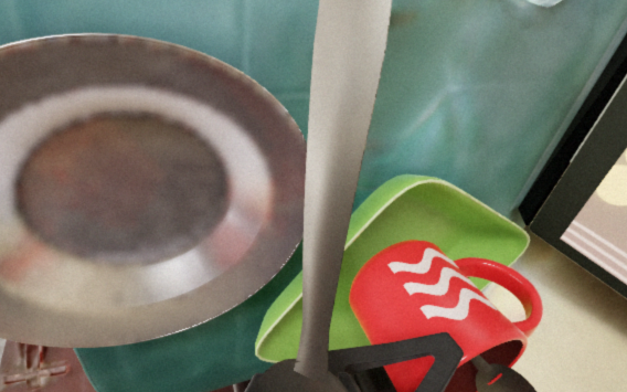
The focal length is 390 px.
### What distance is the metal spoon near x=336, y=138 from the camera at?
8.1 cm

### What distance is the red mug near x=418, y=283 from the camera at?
25.0 cm

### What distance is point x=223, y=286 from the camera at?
27.1 cm

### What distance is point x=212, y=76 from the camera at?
17.0 cm

